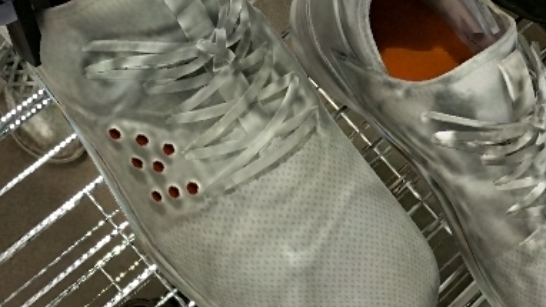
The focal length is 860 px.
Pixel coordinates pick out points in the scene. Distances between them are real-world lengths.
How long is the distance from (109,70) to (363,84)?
15.4cm

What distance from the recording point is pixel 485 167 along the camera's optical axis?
442 millimetres

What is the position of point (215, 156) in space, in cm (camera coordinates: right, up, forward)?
(-2.6, -0.1, 38.3)

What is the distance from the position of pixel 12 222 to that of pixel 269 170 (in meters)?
1.030

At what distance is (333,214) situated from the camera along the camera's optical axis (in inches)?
15.71

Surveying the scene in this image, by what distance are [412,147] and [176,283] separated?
149 millimetres

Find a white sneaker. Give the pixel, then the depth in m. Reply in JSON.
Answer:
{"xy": [298, 250], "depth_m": 0.395}

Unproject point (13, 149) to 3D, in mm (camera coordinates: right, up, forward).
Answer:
(-412, 7, 1360)

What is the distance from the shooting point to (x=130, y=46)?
357 mm

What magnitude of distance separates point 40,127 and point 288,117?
0.998 meters

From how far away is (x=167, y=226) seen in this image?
1.311ft

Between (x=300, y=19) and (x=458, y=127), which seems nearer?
(x=458, y=127)

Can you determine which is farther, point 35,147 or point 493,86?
point 35,147

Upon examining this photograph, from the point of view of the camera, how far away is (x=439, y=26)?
1.717ft

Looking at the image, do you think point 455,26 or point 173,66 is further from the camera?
point 455,26

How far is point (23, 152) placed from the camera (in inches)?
53.62

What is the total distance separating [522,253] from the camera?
456 mm

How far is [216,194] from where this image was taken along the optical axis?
1.268ft
